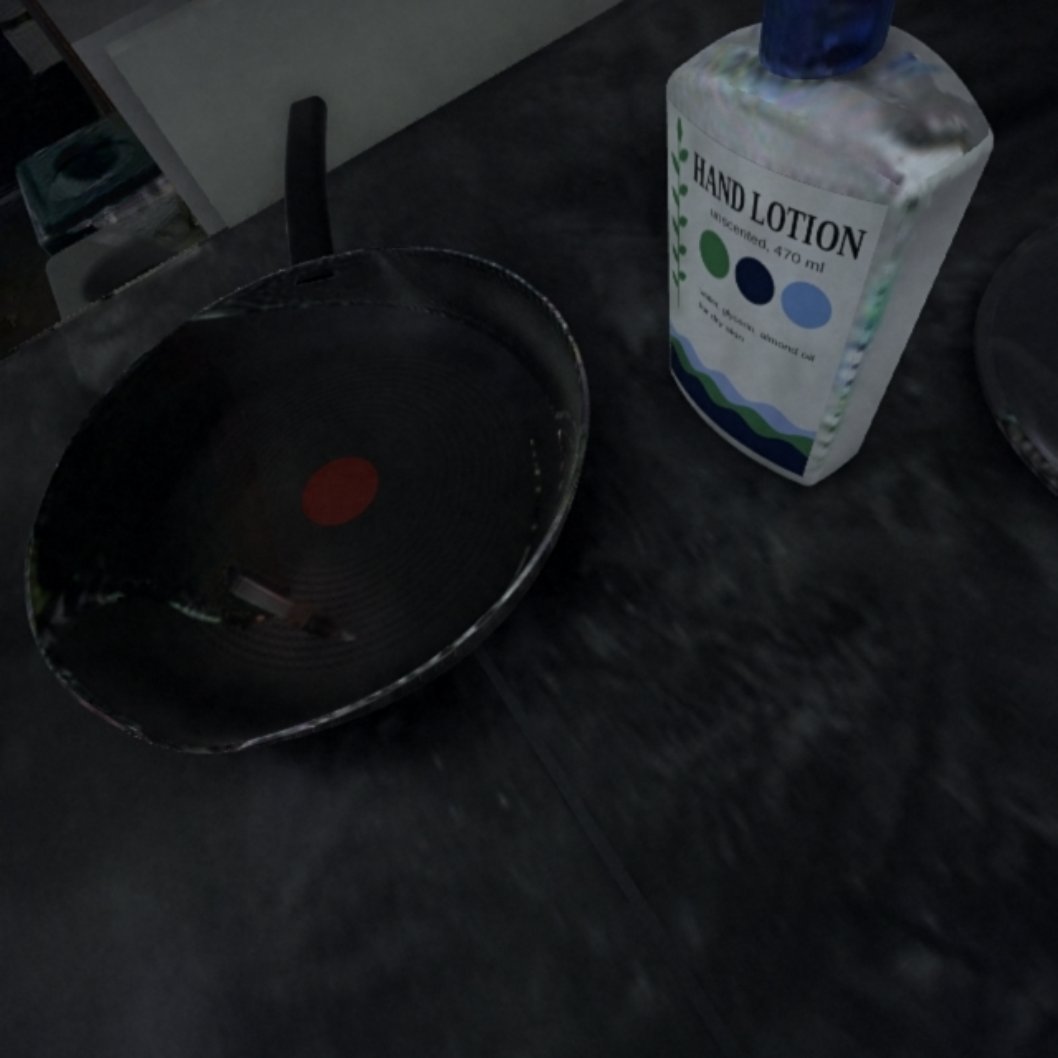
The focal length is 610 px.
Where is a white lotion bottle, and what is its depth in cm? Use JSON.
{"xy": [885, 182], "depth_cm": 14.9}
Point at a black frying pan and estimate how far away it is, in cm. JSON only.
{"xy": [419, 425], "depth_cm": 32.5}
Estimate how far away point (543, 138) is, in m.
0.44
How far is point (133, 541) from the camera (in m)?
0.32
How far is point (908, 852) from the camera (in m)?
0.19
